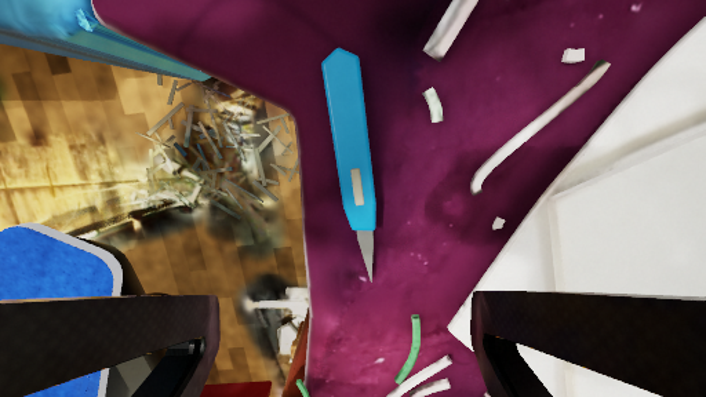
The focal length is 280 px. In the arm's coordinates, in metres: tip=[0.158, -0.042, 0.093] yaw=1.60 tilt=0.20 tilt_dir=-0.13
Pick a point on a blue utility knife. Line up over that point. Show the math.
Blue utility knife: pixel (353, 160)
Where the gripper would land: (357, 195)
Error right in the picture ≈ -0.003 m
Error up in the picture ≈ 0.025 m
Picture right, in the arm's axes = (cos(yaw), sin(yaw)) = (cos(1.60), sin(1.60)) = (-0.029, 1.000)
Picture up, in the arm's axes = (-sin(yaw), cos(yaw)) = (-1.000, -0.029)
Move = error right × picture right + error up × picture up = -0.003 × (-0.029, 1.000) + 0.025 × (-1.000, -0.029) = (-0.025, -0.004) m
Goal = tip + move = (0.158, -0.042) + (-0.025, -0.004) = (0.133, -0.046) m
Length of the move = √((-0.025)² + (-0.004)²) = 0.025 m
Already lined up (within 0.02 m)? 0.025 ≥ 0.02, so no
